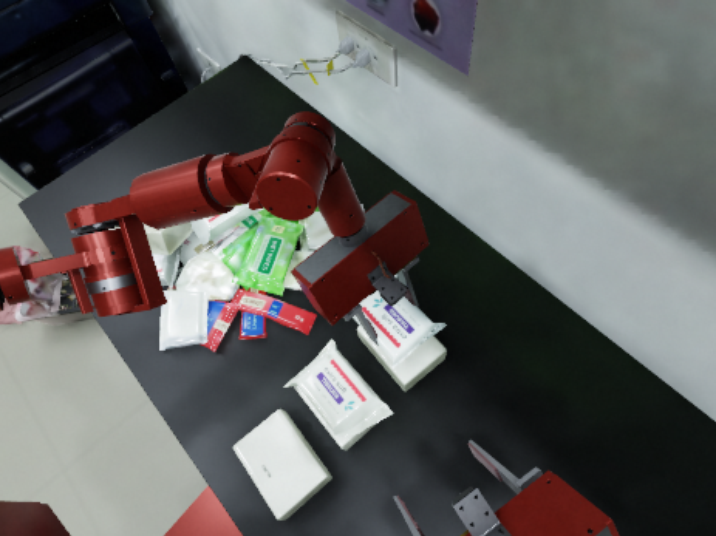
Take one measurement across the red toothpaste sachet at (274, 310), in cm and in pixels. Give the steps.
Real size ≈ 14.7 cm
Edges: (235, 296), (312, 324)
Size in the image = sqrt((312 - 235)^2 + (324 - 296)^2) = 82 px
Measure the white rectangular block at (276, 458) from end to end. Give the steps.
Real size ≈ 12.3 cm
Edges: (255, 428), (306, 500)
Size in the image = sqrt((306 - 255)^2 + (500 - 428)^2) = 88 px
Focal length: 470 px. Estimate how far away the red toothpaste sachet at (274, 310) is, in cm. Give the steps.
Depth = focal length * real size / size in the image = 470 * 14.7 / 82 = 84.3 cm
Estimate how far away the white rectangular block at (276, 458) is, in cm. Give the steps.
Depth = focal length * real size / size in the image = 470 * 12.3 / 88 = 65.7 cm
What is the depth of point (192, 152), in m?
1.001
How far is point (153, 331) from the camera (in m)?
0.822
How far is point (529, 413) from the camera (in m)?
0.703
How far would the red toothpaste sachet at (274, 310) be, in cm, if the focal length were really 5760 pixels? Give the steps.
Depth = focal length * real size / size in the image = 5760 * 14.7 / 82 = 1032.6 cm
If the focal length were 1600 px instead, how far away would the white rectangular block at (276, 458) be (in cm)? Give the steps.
Depth = focal length * real size / size in the image = 1600 * 12.3 / 88 = 223.6 cm
